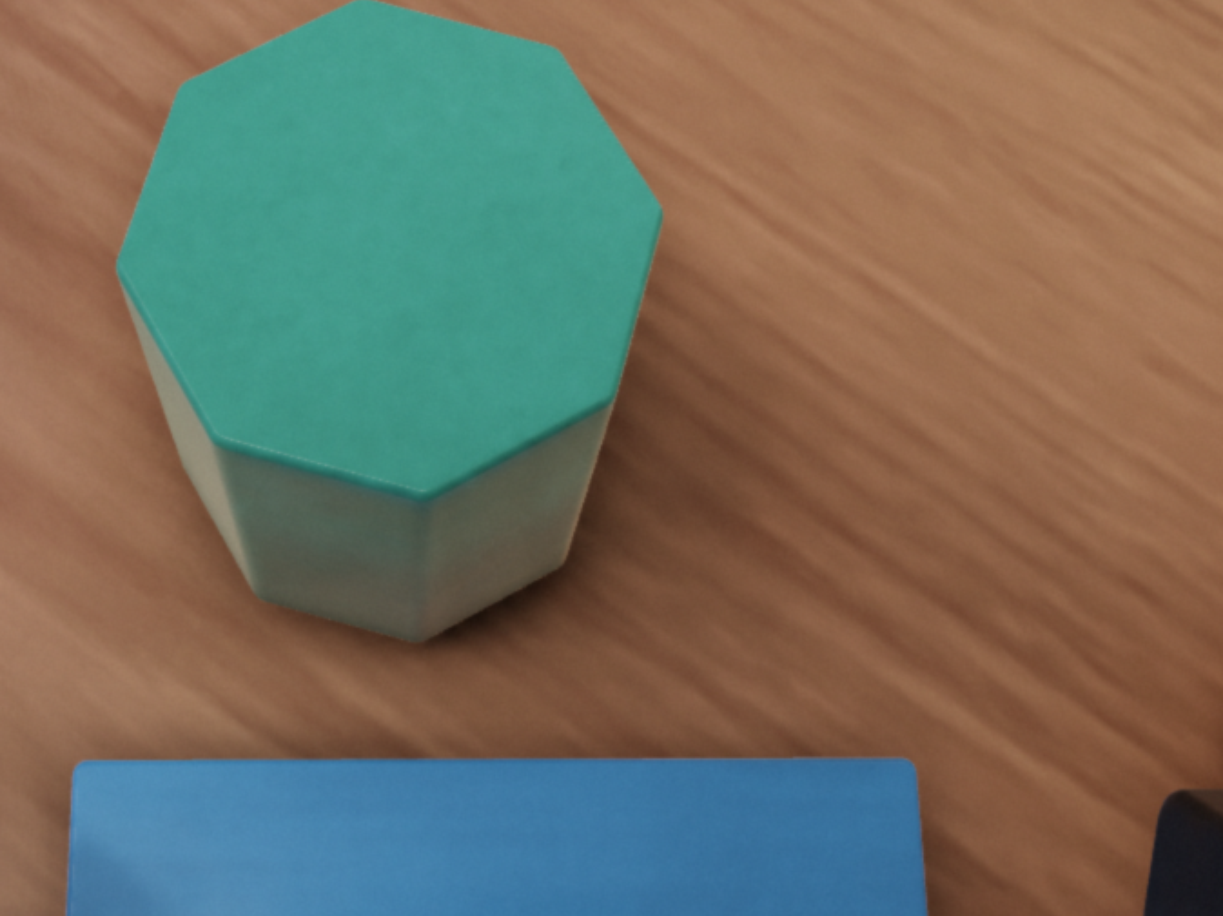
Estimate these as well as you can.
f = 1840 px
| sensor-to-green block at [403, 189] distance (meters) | 0.126 |
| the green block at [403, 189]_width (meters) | 0.035 |
